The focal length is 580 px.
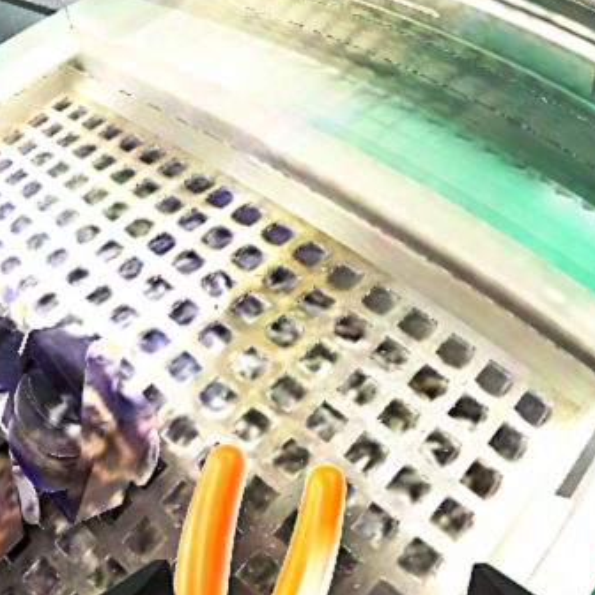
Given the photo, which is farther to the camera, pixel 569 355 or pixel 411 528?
pixel 569 355

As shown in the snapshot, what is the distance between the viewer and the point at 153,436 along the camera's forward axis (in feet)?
0.544

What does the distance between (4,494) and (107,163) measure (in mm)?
179

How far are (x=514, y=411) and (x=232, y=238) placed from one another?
0.440 feet

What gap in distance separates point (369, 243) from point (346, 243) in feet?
0.035

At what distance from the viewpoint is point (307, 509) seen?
5.94 inches

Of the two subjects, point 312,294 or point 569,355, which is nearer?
point 569,355

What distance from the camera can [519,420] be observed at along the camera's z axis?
18.7 centimetres

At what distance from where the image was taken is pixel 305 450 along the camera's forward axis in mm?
188

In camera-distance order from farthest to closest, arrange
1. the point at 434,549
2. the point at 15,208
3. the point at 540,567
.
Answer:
the point at 15,208, the point at 434,549, the point at 540,567

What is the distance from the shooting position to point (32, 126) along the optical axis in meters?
0.310

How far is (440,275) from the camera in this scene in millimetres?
214

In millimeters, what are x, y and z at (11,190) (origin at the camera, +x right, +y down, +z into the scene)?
(-145, -59, 270)

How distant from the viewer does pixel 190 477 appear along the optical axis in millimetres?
180

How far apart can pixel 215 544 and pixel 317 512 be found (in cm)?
3.0

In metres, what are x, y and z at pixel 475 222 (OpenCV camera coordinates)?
(0.068, -0.031, 0.218)

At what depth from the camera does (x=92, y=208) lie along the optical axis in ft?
0.842
